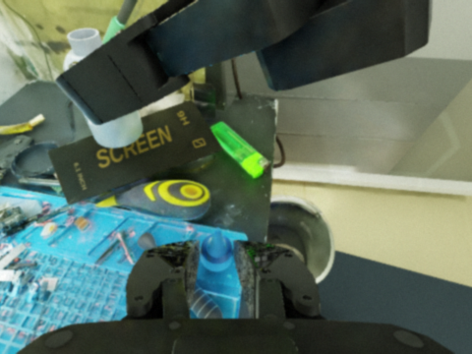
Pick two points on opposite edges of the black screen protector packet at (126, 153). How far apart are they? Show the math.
Actual span ~ 14.6 cm
Edges: (58, 178), (207, 124)
Apparent span = sqrt((207 - 58)**2 + (178 - 124)**2) = 158 px
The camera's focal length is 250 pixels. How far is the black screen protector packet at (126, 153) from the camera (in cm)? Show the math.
Depth = focal length * actual span / apparent span = 250 * 14.6 / 158 = 23.1 cm
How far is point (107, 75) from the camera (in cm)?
9.9
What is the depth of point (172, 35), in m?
0.08
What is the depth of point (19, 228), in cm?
20.9
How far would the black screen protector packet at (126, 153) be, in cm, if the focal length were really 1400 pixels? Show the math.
Depth = focal length * actual span / apparent span = 1400 * 14.6 / 158 = 129.4 cm
